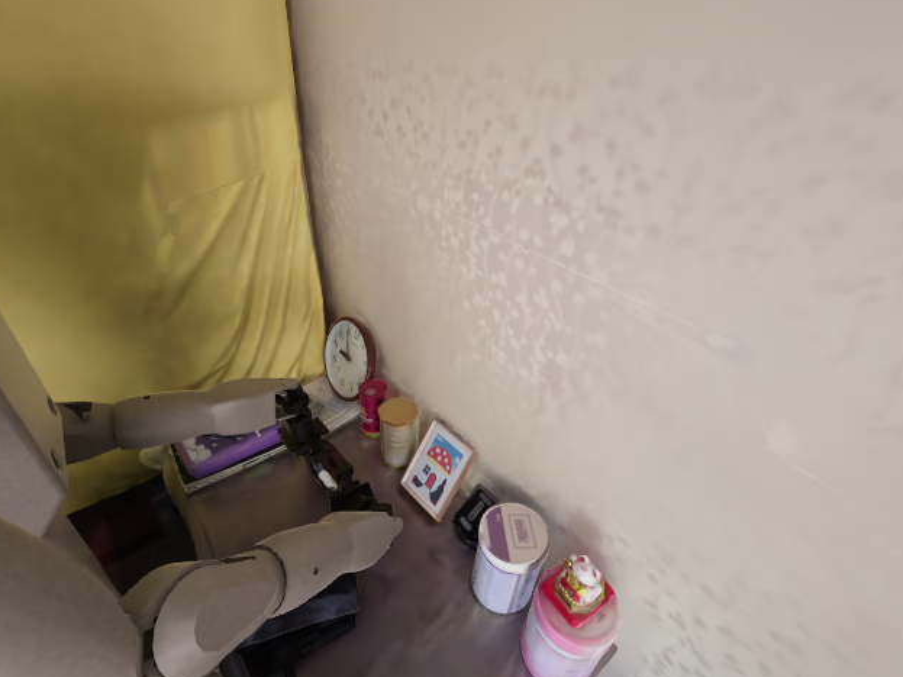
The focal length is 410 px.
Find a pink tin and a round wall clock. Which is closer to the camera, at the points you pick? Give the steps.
Pink tin: pixel (539, 660), depth ≈ 70.2 cm
Round wall clock: pixel (350, 337), depth ≈ 126.1 cm
Depths: 70.2 < 126.1
Answer: pink tin
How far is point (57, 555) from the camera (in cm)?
35.0
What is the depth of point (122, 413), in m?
0.756
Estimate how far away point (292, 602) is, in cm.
56.2
